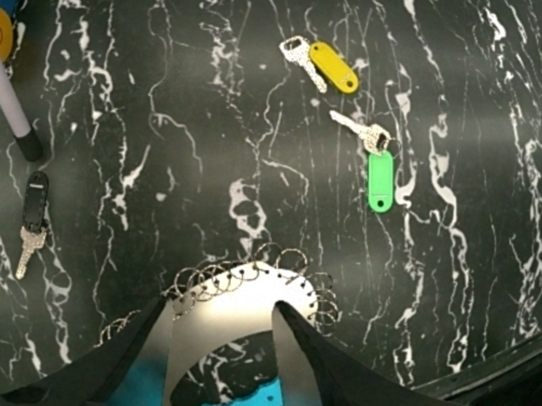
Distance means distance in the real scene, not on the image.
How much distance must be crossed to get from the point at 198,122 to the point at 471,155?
0.243 meters

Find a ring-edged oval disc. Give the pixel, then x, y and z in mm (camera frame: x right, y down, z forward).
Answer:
(209, 314), at (-43, 81, 229)

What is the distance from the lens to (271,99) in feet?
0.796

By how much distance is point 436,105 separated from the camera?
26.4 centimetres

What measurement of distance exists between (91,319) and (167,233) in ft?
0.309

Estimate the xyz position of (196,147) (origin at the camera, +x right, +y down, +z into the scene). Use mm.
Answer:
(-54, -40, 234)

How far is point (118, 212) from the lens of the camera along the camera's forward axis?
22.5cm

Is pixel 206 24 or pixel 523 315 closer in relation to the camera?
pixel 206 24

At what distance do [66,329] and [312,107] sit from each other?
10.33 inches

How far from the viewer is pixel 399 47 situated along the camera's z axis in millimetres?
261

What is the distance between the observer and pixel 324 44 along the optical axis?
24.5 cm

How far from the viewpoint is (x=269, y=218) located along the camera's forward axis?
9.48 inches

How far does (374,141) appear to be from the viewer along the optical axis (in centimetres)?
24.8

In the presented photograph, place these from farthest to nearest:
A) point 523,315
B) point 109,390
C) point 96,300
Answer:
point 523,315, point 96,300, point 109,390

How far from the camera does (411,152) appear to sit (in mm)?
259

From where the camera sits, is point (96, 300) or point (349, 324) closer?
point (96, 300)

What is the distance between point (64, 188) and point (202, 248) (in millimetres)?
117

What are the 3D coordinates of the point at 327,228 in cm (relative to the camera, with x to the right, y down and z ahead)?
(4.2, 1.9, 24.7)
